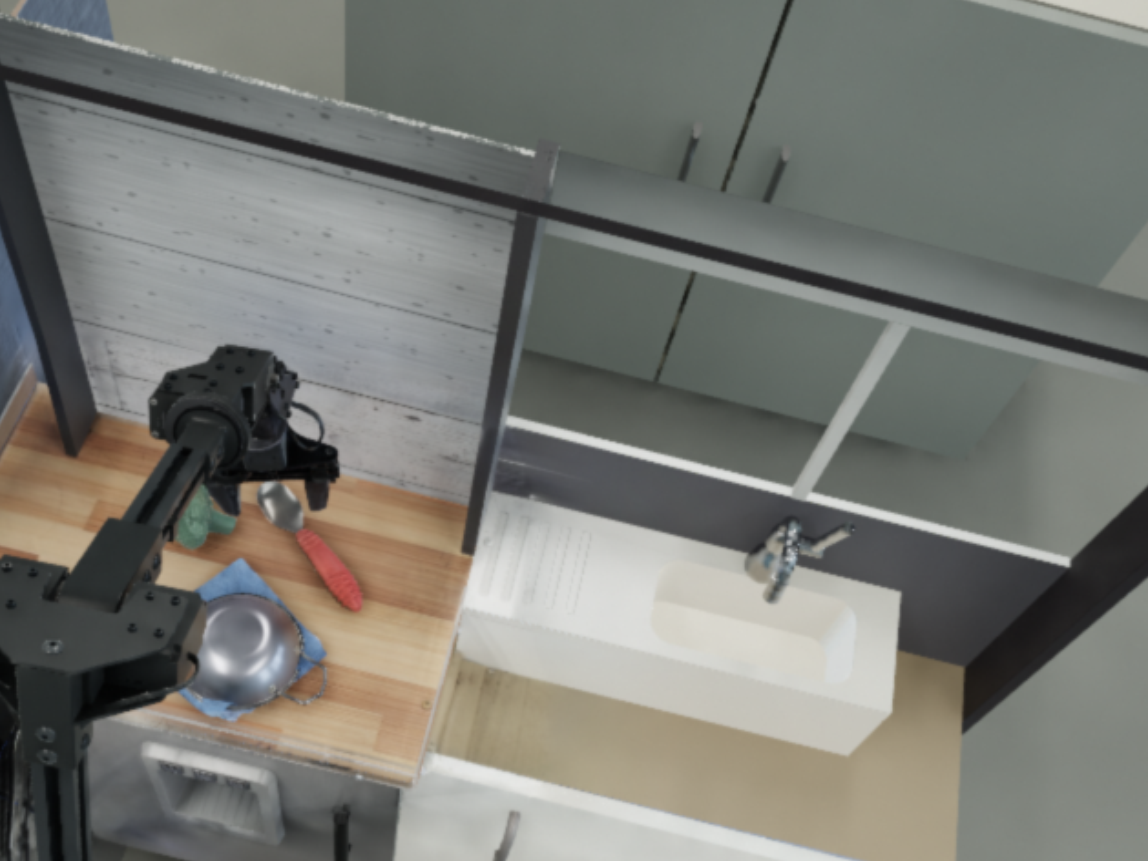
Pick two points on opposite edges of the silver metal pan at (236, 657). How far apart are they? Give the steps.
Actual span ~ 8.3 cm
Edges: (249, 709), (277, 604)
Apparent span = sqrt((277 - 249)**2 + (709 - 604)**2) = 109 px
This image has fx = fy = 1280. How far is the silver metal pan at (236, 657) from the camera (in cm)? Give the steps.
Distance from the camera = focal length * actual span / apparent span = 1280 * 8.3 / 109 = 97.5 cm
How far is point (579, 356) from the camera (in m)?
1.754
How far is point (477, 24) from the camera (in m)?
1.328
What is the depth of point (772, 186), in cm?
139.9
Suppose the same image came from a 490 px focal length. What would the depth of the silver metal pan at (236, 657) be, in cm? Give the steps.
Distance from the camera = focal length * actual span / apparent span = 490 * 8.3 / 109 = 37.3 cm
